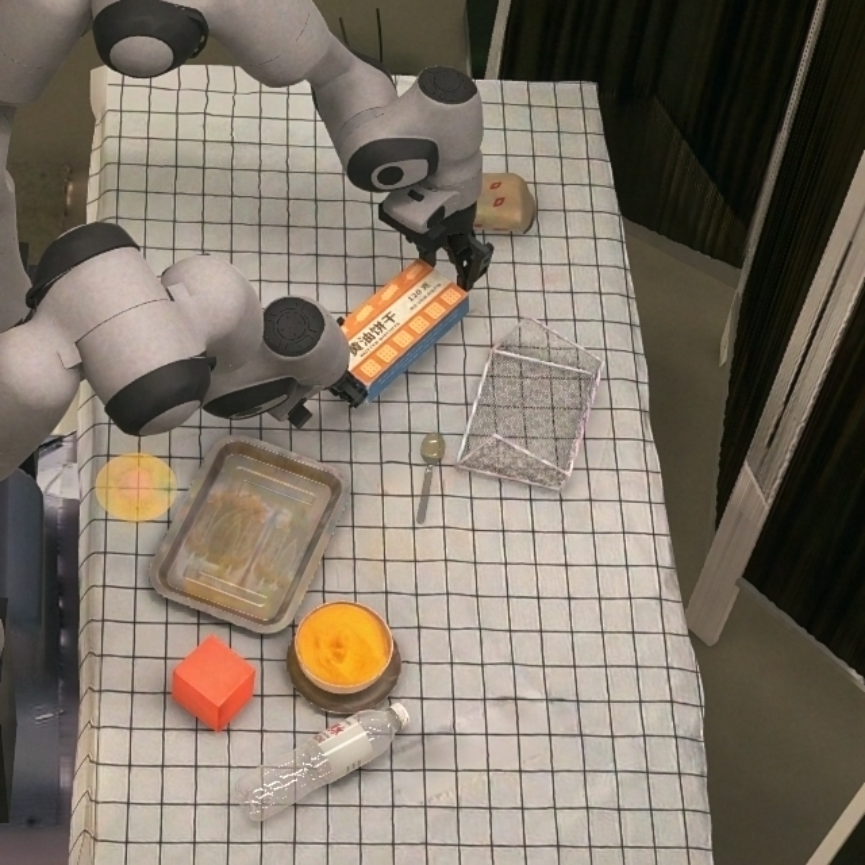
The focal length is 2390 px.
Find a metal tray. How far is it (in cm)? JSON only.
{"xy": [234, 500], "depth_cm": 294.7}
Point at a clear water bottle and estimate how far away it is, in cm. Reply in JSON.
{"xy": [325, 767], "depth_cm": 271.0}
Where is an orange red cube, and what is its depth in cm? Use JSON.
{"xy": [219, 683], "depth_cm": 273.2}
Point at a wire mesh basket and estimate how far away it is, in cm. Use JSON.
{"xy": [523, 480], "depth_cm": 300.6}
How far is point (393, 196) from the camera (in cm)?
290.7
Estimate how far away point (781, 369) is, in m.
3.187
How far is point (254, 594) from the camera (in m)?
2.876
